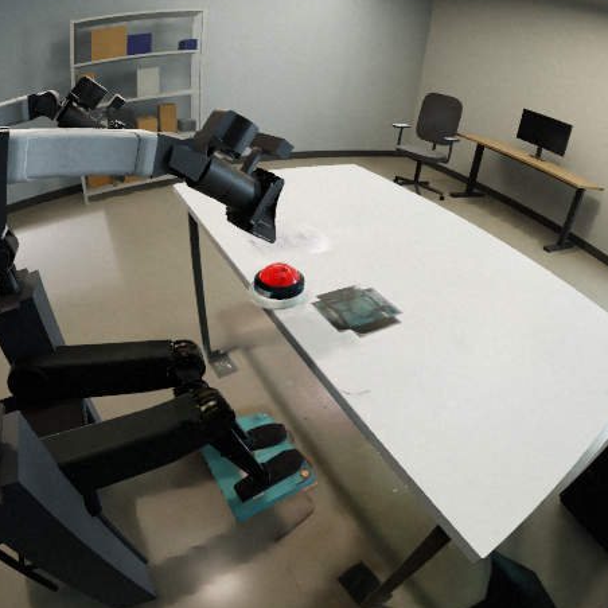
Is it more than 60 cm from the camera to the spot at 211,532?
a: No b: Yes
b

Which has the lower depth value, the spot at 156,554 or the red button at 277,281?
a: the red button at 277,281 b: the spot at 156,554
a

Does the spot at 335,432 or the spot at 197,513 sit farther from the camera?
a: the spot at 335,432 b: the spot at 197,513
a

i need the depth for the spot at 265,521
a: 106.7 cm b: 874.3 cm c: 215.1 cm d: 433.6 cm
a

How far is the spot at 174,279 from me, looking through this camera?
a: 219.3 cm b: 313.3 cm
a

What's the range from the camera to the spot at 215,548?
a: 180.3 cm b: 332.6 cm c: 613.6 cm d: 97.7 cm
d

